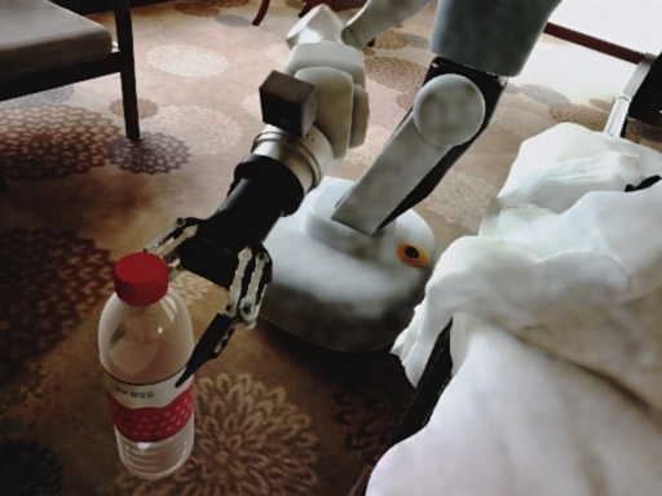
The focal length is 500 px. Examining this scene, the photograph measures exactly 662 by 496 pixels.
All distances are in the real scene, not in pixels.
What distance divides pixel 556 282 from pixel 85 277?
1.28 metres

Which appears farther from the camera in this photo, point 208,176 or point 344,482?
point 208,176

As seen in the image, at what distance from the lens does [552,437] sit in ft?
2.08

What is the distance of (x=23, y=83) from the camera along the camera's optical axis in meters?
1.60

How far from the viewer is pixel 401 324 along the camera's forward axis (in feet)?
4.39

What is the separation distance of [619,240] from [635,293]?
82mm

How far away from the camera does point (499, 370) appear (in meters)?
0.72

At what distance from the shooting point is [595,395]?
0.72 m

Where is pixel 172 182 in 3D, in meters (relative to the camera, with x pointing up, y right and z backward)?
(0.248, -0.602, -1.882)

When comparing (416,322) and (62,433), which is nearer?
(416,322)

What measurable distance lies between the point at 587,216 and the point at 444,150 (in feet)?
1.26

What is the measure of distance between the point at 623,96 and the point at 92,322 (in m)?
1.90

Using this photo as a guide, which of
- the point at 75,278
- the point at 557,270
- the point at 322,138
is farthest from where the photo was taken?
the point at 75,278

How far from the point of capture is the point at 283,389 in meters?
1.29

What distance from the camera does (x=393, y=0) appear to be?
0.75 m

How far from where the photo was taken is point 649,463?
2.082ft

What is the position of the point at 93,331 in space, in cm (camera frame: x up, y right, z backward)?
(-22.2, -63.1, -131.7)
